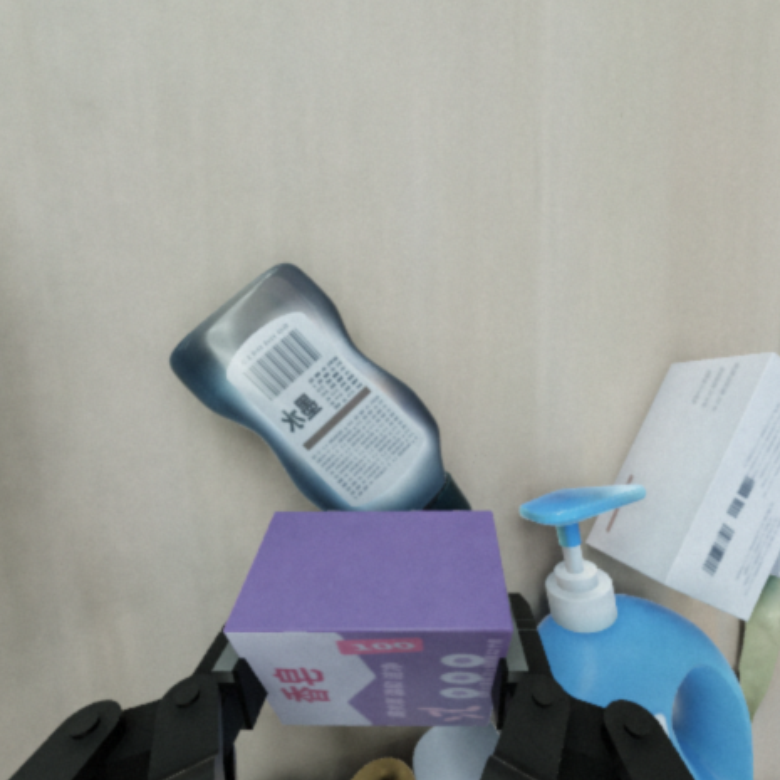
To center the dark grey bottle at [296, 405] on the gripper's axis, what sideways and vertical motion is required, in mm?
left: 36; up: 60
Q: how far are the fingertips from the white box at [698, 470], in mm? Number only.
165
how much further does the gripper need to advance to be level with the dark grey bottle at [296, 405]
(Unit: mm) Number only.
35
